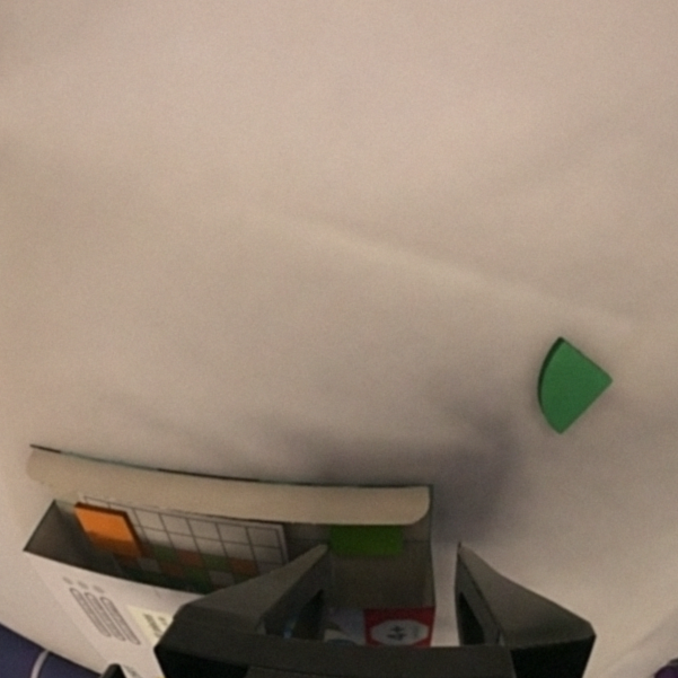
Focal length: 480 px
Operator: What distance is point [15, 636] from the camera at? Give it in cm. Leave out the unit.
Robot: 28.7
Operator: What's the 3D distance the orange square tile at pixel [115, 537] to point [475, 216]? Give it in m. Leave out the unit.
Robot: 0.185
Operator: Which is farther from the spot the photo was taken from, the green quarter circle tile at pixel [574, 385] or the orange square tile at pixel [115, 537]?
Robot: orange square tile
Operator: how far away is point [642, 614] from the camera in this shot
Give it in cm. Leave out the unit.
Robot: 20.4
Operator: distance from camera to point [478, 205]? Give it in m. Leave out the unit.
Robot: 0.117
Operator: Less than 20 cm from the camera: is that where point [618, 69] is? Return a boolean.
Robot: true
